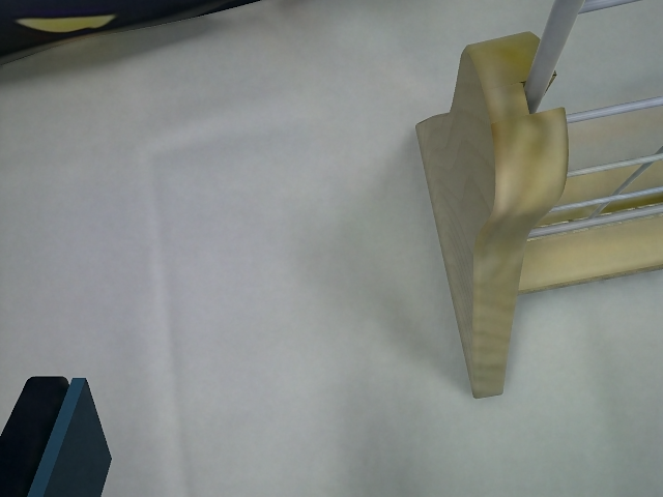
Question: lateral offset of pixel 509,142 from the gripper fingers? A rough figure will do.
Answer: It comes to 0.02 metres right.

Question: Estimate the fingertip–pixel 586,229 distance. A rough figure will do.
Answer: Looks like 0.21 metres.

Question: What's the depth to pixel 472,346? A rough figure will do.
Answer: Roughly 0.24 metres.

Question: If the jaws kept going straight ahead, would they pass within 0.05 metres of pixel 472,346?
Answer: No.

